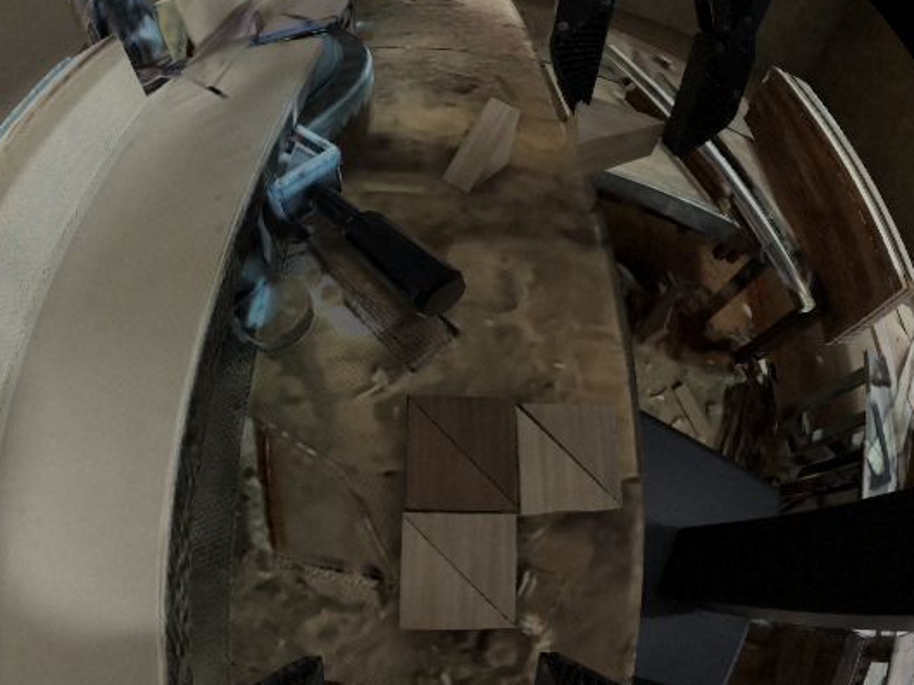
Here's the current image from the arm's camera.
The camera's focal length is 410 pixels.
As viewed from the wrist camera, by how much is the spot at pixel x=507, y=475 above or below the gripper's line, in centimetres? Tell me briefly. About 3.7 cm up.
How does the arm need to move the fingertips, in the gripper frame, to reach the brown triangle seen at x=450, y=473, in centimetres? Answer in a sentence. Shift 1.1 cm to the right, 3.8 cm up and 8.3 cm forward.
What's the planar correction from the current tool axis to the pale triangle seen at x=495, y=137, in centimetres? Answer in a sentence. Go 5.0 cm to the right and 24.0 cm up.
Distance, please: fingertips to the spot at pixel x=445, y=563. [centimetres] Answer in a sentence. The gap is 6.8 cm.
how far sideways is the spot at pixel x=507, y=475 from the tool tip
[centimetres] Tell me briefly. 3.6 cm to the right.
